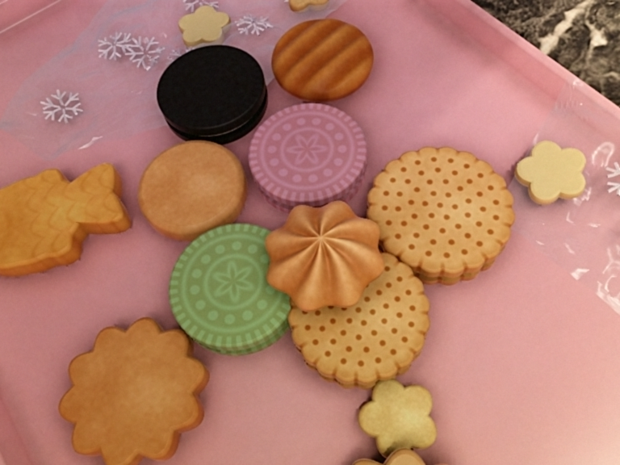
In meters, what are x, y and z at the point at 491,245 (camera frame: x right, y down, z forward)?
(0.055, 0.004, 0.167)

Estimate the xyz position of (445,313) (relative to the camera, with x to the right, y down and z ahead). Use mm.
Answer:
(42, 25, 171)

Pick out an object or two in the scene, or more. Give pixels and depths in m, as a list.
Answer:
- swirl cookie (336,274): 0.156 m
- striped oval cookie (336,63): 0.207 m
- small pale yellow cookie (405,408): 0.154 m
- pink round cookie (293,162): 0.187 m
- fish shaped cookie (68,215): 0.187 m
- flower cookie (123,416): 0.157 m

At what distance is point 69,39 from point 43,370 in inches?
5.65

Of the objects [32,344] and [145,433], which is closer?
[145,433]

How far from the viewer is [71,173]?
0.677ft

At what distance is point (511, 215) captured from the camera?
17.1cm

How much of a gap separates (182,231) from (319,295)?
0.054 m

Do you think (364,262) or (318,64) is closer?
(364,262)

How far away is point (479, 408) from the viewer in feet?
0.517

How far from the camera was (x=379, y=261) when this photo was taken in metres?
0.160

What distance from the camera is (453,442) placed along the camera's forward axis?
154mm

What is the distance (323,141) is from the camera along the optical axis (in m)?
0.190

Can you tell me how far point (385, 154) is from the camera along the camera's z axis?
19.9cm

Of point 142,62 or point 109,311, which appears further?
point 142,62

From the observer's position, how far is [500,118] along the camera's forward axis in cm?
20.1

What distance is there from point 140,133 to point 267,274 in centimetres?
8.7

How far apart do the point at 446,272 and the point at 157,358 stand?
3.51 inches
